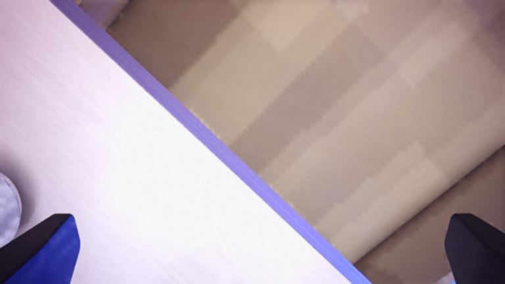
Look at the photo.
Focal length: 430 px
Question: sideways offset the spot at (409, 194) vs gripper
(1) right: 15.2 centimetres
(2) left: 15.2 centimetres
Answer: (1) right: 15.2 centimetres

Question: How far is the fingertip position from the spot at (405, 244)?
(1) 20.4 centimetres
(2) 58.6 centimetres
(3) 34.6 centimetres
Answer: (3) 34.6 centimetres

Question: Report fingertip-to-spot at (123, 60) range.
(1) 7.7 centimetres
(2) 14.2 centimetres
(3) 2.2 centimetres
(4) 4.1 centimetres
Answer: (2) 14.2 centimetres

Question: I need the approach-axis distance from the fingertips to the spot at (409, 194).
(1) 14.6 centimetres
(2) 26.9 centimetres
(3) 90.6 centimetres
(4) 49.3 centimetres
Answer: (2) 26.9 centimetres

